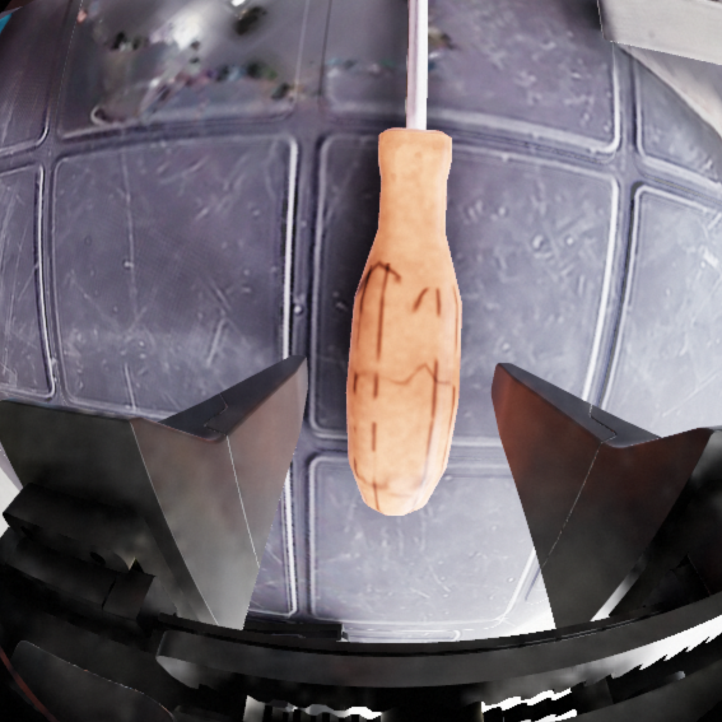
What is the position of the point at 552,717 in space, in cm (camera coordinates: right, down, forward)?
(2.7, 5.3, 3.8)

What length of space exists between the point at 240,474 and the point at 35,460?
0.04 meters

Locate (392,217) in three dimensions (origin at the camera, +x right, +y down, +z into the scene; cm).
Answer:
(0.8, -3.5, 9.3)

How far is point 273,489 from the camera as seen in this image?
3.36 inches

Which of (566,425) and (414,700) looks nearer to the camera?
(414,700)

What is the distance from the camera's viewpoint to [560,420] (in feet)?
0.24

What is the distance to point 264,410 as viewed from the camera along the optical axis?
0.253 feet

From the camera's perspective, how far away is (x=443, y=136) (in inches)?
3.39

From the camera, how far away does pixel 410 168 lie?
0.09 metres

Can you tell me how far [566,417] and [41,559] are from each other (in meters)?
0.09

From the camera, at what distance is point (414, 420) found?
4.00 inches

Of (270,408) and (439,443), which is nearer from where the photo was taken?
(270,408)

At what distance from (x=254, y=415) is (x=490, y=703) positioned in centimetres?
5.9

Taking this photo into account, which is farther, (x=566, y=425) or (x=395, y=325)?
(x=395, y=325)

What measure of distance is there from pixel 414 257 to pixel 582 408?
2.04 inches

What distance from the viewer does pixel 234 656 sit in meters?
0.03

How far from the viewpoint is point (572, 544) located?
66mm
